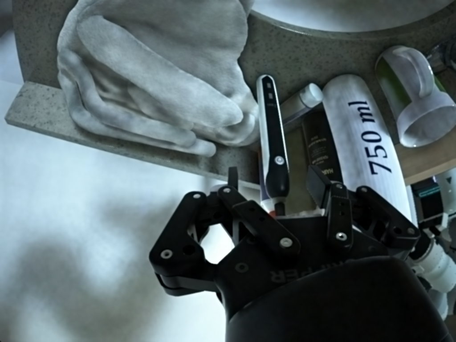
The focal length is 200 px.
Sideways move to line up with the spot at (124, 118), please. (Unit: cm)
Left by 15.9 centimetres

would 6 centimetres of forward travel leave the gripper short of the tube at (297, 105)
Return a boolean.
True

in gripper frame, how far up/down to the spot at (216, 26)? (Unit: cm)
Up by 13.5 centimetres

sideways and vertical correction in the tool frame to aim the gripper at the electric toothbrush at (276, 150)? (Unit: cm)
Right by 0.8 centimetres; up by 1.3 centimetres

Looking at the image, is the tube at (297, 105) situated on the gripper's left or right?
Right

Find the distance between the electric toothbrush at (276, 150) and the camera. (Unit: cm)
Roughly 19.1 centimetres

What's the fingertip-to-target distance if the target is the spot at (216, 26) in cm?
Roughly 15.0 centimetres

